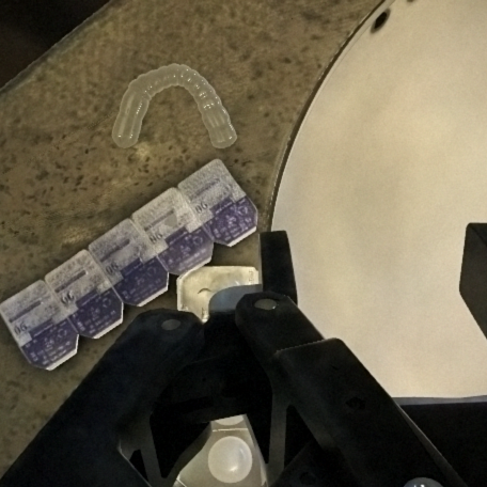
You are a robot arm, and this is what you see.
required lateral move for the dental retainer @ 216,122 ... left
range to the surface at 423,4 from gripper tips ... 305mm
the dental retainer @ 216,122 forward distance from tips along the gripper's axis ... 194mm
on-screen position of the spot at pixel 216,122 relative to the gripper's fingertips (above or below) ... above
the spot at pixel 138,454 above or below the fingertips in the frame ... below
